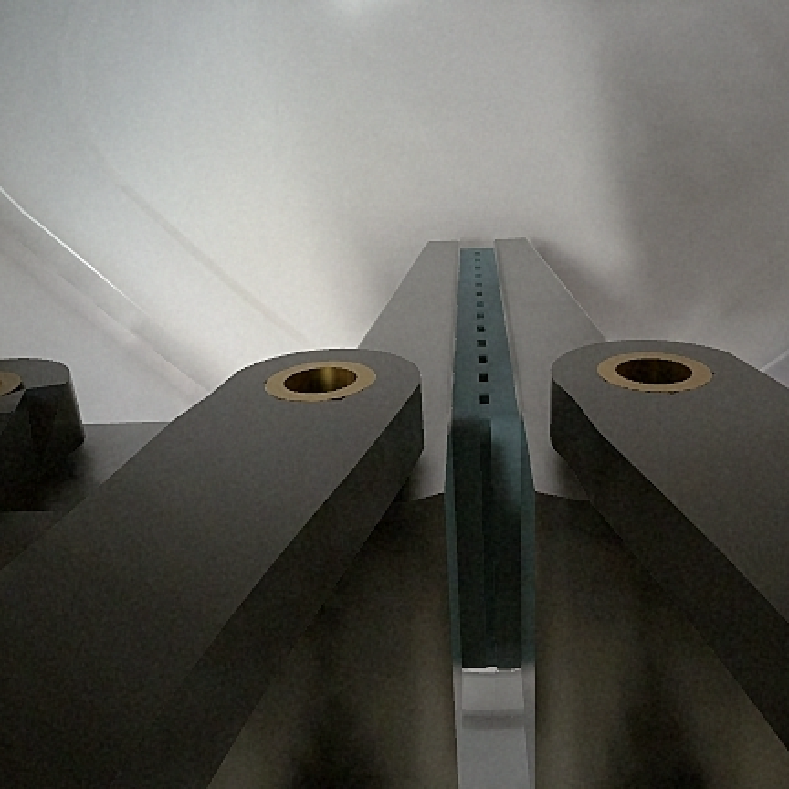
Your fingertips get to pixel column 369, row 2 if you move the hand 1.5 cm to the left, 4.2 cm up and 0.8 cm forward.
The planar move that aligns the end effector with pixel column 313, row 157 is 2.5 cm to the left and 2.2 cm up.
Centering the claw on pixel column 198, row 326 means moving it 4.7 cm to the left and 0.6 cm down.
